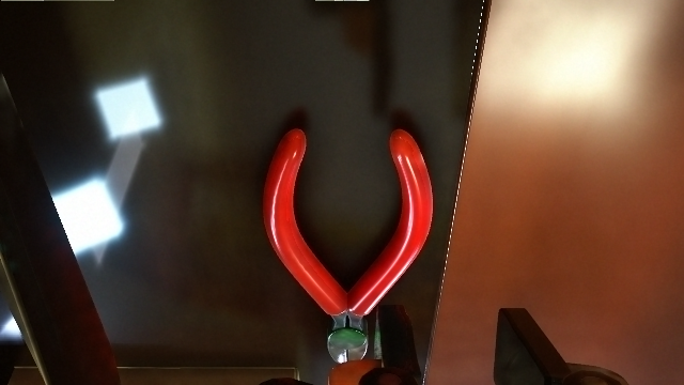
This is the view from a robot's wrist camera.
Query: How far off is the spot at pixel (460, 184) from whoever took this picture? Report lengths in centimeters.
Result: Somewhere near 19.7 centimeters.
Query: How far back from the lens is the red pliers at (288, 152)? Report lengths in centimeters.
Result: Depth: 18.0 centimeters.
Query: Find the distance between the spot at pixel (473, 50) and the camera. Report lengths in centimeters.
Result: The depth is 16.6 centimeters.
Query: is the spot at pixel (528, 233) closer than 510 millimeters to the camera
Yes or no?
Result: Yes
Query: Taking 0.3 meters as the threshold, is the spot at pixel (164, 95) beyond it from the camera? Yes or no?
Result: No
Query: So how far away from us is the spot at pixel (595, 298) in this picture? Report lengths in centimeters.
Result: Estimated at 23.7 centimeters.
